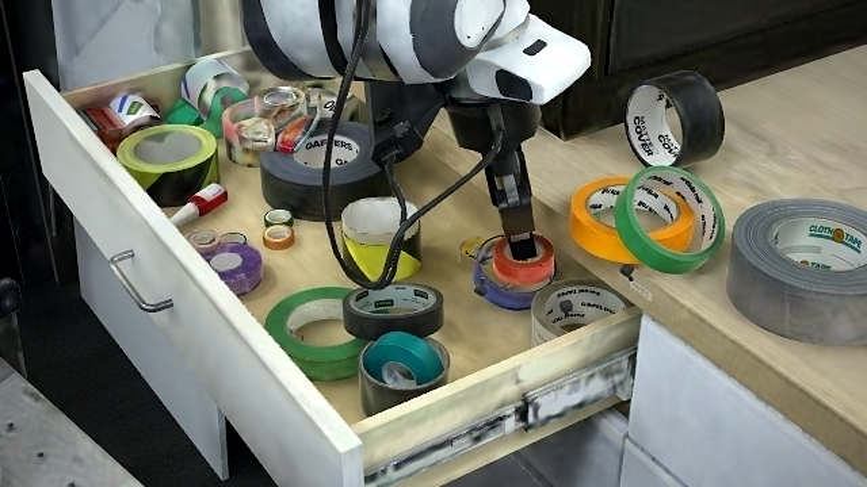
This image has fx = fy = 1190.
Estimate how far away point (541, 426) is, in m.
1.048
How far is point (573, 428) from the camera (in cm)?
115.7
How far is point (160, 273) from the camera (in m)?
1.165
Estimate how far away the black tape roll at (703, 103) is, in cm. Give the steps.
Physical size ≈ 8.7 cm
Edge pixels: (661, 75), (686, 166)
Apparent size = sqrt((686 - 661)^2 + (166 - 75)^2) = 94 px
Depth = focal length * physical size / apparent size = 1190 * 8.7 / 94 = 110.1 cm
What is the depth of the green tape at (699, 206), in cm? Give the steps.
Physical size ≈ 9.0 cm
Edge pixels: (629, 181), (708, 259)
Apparent size = sqrt((708 - 629)^2 + (259 - 181)^2) = 111 px
Depth = focal length * physical size / apparent size = 1190 * 9.0 / 111 = 96.5 cm
